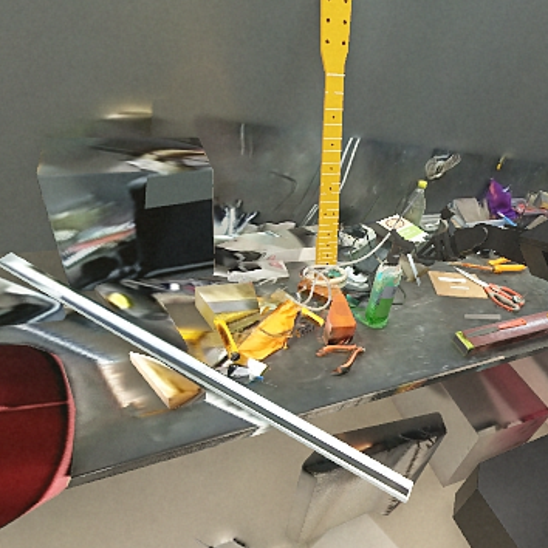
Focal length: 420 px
From this vantage point, how far off is the tan wedge block at [154, 372]? Use a full sentence.
The depth of the tan wedge block at [154, 372] is 81.1 cm.
Depth check: is the pale yellow block at [212, 302] in front of the long aluminium rail at [239, 395] from the camera's point of view?
No.
Determine the distance from the long aluminium rail at [239, 395] to point [280, 315]. Use a full sentence.
In the real scene, the long aluminium rail at [239, 395] and point [280, 315] are separated by 21.9 cm, point to point.
Report the depth value at the dark glossy box at [132, 181]. Use a full sentence.
The z-distance from the camera to the dark glossy box at [132, 181] is 87.2 cm.
